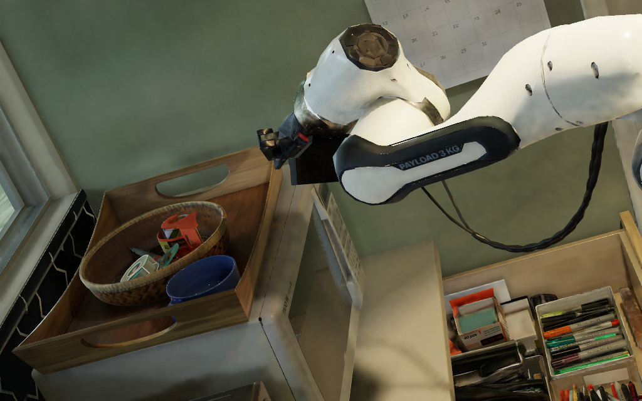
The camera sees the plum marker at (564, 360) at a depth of 183 cm.
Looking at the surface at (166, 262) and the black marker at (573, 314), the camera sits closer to the surface at (166, 262).
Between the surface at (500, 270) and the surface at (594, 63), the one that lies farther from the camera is the surface at (500, 270).
